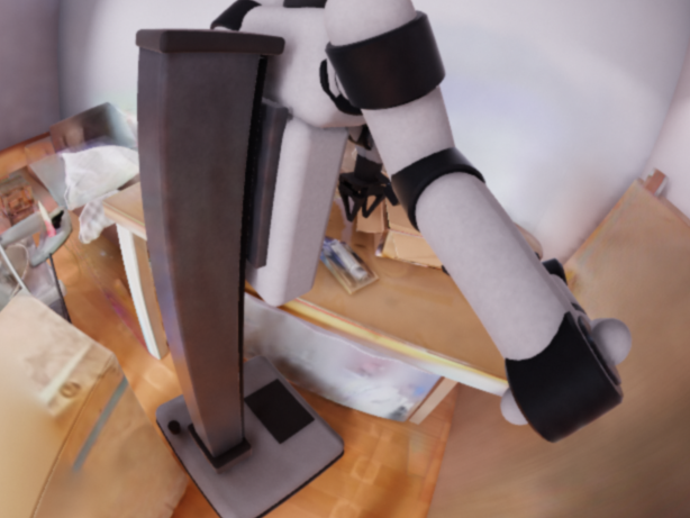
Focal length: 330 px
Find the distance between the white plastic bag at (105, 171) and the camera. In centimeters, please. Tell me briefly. Approximately 135.9 centimeters.
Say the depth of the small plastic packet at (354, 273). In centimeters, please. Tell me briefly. 75.1 centimeters.
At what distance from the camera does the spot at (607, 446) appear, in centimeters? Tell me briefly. Roughly 51.6 centimeters.
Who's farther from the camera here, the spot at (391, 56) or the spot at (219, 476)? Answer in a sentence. The spot at (219, 476) is more distant.
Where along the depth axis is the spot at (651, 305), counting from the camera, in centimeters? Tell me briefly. Maybe 61.3 centimeters.
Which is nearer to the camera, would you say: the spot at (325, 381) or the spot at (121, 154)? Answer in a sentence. The spot at (325, 381) is closest.
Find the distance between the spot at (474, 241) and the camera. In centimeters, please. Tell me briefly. Roughly 24.4 centimeters from the viewpoint.
